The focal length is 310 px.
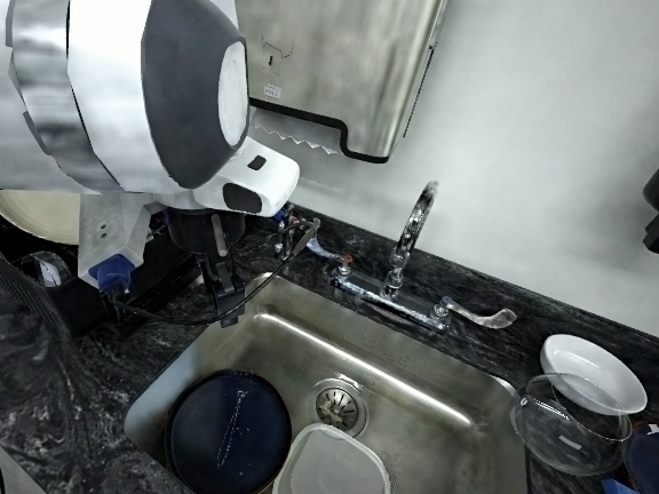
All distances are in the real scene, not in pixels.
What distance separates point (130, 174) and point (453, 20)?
520 mm

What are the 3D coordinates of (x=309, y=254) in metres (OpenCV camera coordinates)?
(-0.056, 0.018, 0.758)

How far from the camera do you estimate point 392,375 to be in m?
0.694

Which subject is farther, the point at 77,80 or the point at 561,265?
the point at 561,265

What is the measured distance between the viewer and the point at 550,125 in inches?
19.65

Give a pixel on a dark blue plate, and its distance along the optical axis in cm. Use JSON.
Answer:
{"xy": [216, 400], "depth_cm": 55.6}

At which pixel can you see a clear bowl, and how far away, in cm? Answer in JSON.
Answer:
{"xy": [578, 429], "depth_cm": 43.7}

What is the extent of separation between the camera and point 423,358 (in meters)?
0.644

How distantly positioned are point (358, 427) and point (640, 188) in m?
0.582

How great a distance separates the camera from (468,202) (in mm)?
595

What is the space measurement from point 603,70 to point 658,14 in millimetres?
62

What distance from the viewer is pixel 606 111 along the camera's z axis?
1.549 feet

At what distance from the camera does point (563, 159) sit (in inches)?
20.31

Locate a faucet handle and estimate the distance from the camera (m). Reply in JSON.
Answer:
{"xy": [492, 323], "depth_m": 0.590}

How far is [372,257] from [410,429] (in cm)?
34.4

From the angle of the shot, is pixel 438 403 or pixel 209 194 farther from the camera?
pixel 438 403

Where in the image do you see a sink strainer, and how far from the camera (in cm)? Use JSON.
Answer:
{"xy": [343, 407], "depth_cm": 65.3}

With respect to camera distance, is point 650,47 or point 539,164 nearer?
point 650,47

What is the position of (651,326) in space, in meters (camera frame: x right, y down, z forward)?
(0.520, 0.131, 0.596)

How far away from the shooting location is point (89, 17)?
9.8 centimetres

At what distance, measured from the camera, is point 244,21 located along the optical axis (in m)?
0.376
